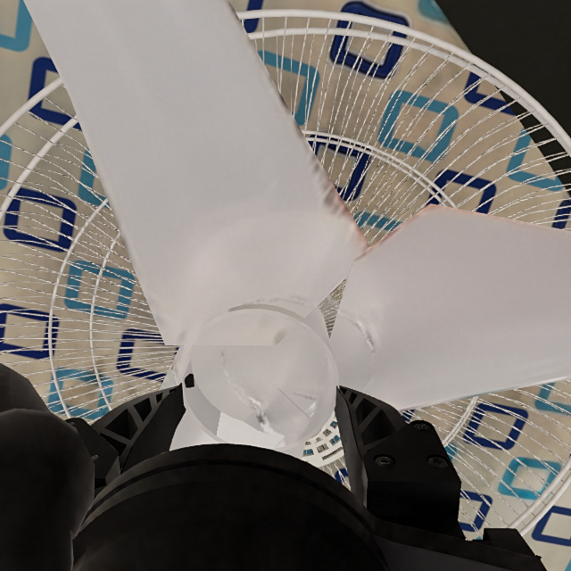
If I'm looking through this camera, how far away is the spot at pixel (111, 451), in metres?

Approximately 0.141 metres.

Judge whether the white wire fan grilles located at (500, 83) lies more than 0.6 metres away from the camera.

Nope.

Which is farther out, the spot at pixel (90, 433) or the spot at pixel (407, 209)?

The spot at pixel (407, 209).

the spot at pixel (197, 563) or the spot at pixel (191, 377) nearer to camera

The spot at pixel (197, 563).

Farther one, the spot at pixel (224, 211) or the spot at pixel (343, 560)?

The spot at pixel (224, 211).

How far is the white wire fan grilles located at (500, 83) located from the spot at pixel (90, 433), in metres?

Approximately 0.291 metres.

